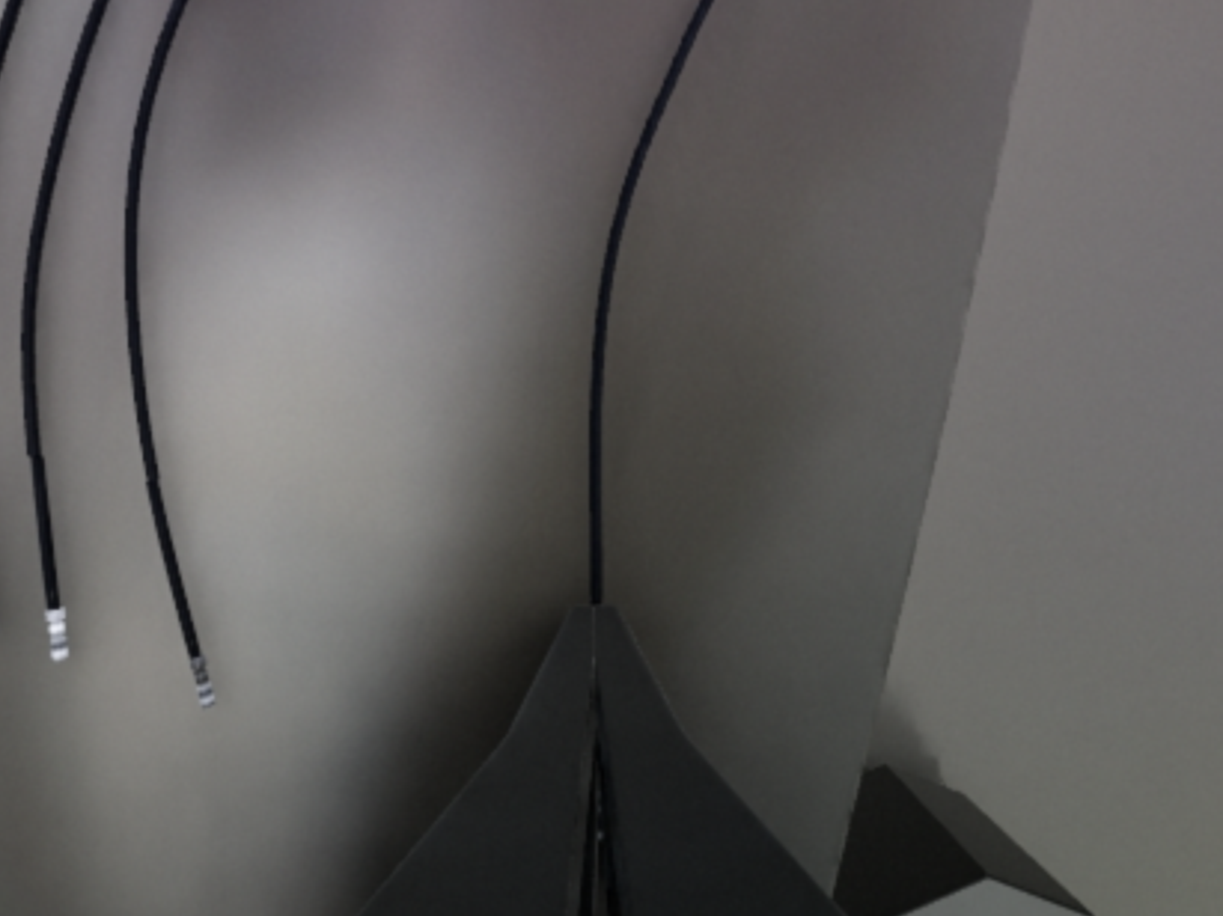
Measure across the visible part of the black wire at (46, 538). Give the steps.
True size ≈ 3.0 cm
Edges: (36, 458), (61, 659)
Apparent size = sqrt((61 - 36)^2 + (659 - 458)^2) = 203 px
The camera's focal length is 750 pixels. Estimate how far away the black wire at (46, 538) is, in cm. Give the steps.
Depth = focal length * true size / apparent size = 750 * 3.0 / 203 = 11.1 cm
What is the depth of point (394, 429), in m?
0.114
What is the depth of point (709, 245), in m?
0.113
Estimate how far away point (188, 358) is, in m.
0.115
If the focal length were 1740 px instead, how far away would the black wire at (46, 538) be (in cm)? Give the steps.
Depth = focal length * true size / apparent size = 1740 * 3.0 / 203 = 25.7 cm
